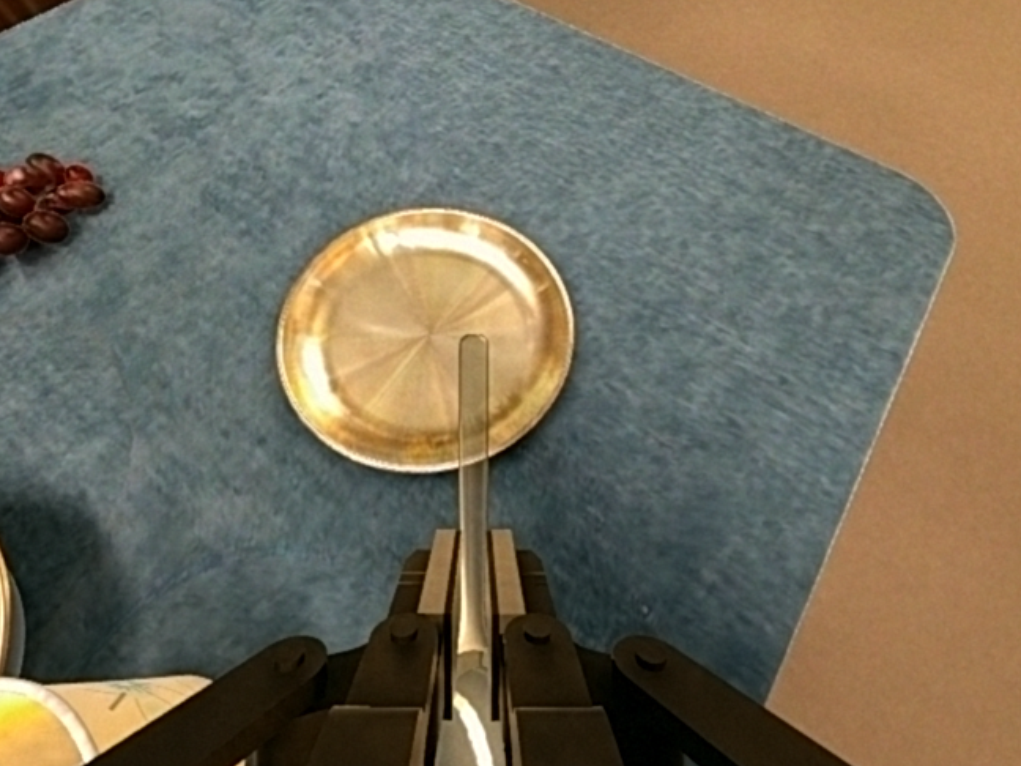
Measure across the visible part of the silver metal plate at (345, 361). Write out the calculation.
Real size ≈ 13.9 cm
Opposite edges: (275, 340), (573, 340)
Apparent size = 573 - 275 = 298 px
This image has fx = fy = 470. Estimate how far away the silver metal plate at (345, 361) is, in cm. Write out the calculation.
Distance from the camera = focal length * real size / apparent size = 470 * 13.9 / 298 = 21.9 cm
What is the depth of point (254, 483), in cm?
20.3
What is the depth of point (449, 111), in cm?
31.2
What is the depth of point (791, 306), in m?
0.24
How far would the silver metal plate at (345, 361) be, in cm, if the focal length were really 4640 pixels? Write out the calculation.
Distance from the camera = focal length * real size / apparent size = 4640 * 13.9 / 298 = 216.4 cm
